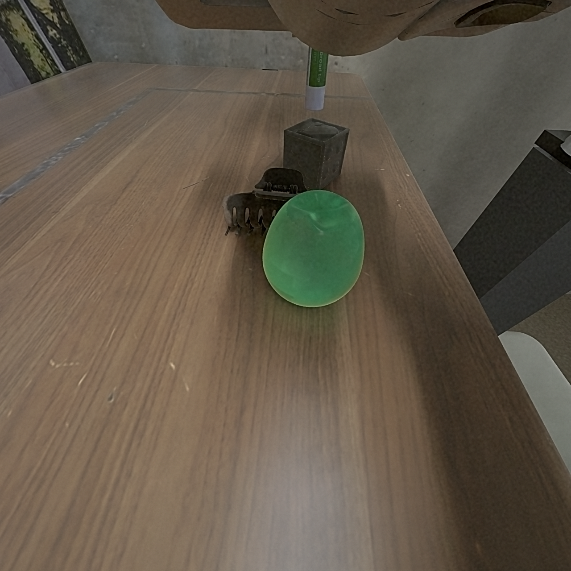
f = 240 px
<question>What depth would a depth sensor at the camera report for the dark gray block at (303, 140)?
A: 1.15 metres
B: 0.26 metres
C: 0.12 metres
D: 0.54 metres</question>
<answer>B</answer>
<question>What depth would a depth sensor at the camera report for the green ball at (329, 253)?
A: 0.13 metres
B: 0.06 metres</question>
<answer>A</answer>
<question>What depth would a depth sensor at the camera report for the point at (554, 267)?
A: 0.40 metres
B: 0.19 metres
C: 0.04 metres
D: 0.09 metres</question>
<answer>A</answer>
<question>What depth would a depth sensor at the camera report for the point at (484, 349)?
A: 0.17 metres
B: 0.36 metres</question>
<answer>A</answer>
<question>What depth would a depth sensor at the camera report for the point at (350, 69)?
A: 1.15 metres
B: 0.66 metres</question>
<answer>B</answer>
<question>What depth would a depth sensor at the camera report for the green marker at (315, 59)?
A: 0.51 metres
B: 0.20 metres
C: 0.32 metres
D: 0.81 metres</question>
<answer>B</answer>
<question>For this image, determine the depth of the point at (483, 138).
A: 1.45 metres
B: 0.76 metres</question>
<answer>B</answer>
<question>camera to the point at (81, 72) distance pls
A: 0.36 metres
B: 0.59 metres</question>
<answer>B</answer>
